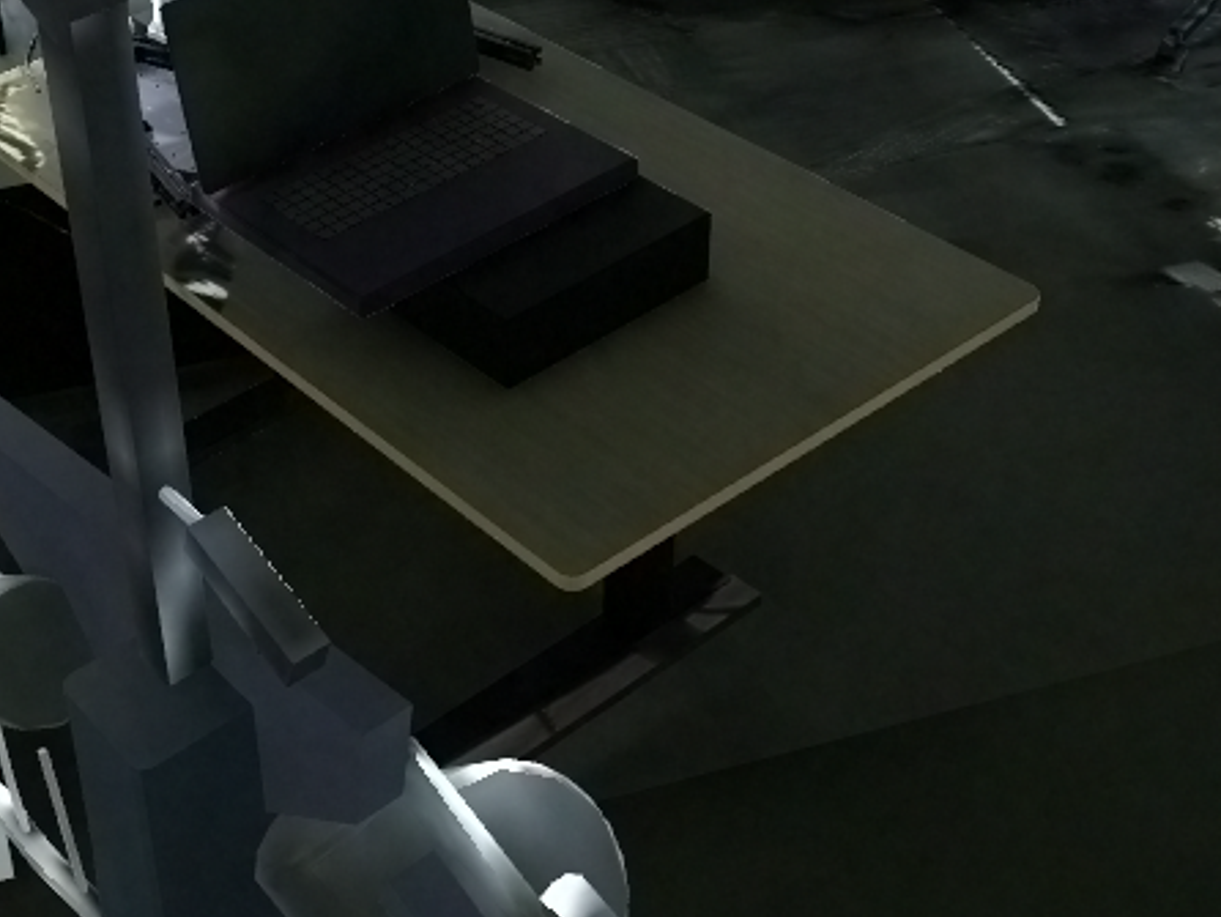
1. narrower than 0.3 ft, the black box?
No
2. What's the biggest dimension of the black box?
Roughly 1 ft
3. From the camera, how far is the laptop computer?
Roughly 8 ft
